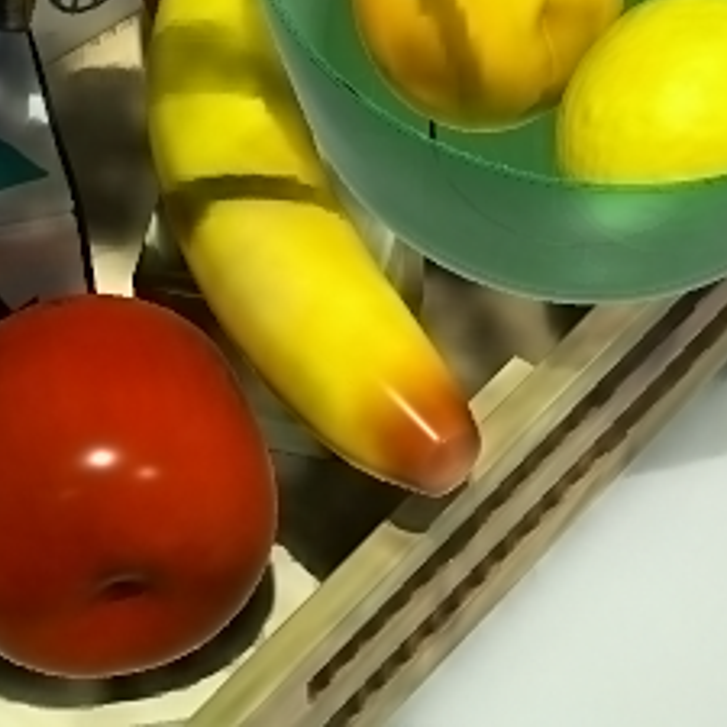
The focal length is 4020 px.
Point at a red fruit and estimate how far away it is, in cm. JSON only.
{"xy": [56, 453], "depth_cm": 82.2}
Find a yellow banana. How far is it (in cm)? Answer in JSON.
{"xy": [399, 428], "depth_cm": 81.3}
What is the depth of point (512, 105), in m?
0.875
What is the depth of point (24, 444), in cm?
82.5
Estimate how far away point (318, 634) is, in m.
0.817
